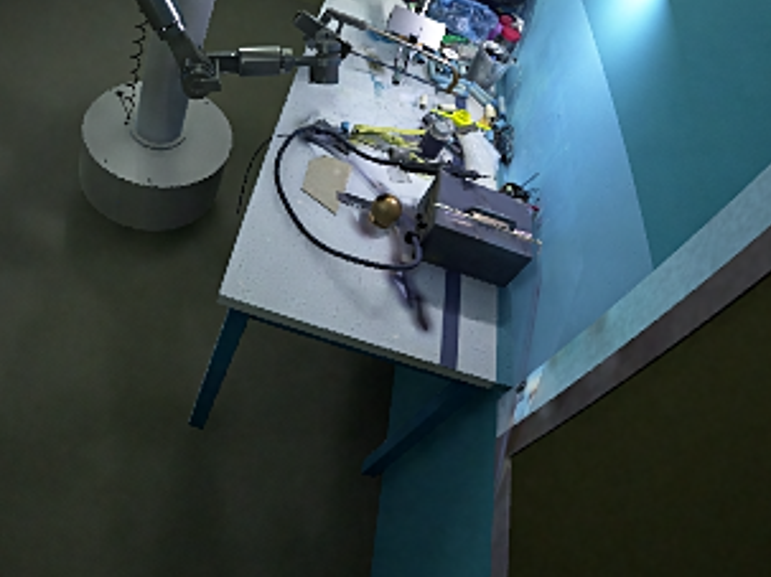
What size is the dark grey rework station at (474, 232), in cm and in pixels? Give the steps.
Real size ≈ 28.7 cm
Opposite edges: (417, 209), (533, 256)
Apparent size = √((533 − 417)² + (256 − 209)²) = 125 px
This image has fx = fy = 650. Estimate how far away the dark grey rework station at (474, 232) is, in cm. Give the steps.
Depth = focal length × real size / apparent size = 650 × 28.7 / 125 = 149.2 cm
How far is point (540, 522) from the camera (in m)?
1.065
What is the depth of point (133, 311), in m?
1.914
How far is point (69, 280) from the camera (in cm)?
187.9
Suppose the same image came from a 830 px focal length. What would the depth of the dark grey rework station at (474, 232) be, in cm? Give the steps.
Depth = focal length × real size / apparent size = 830 × 28.7 / 125 = 190.6 cm
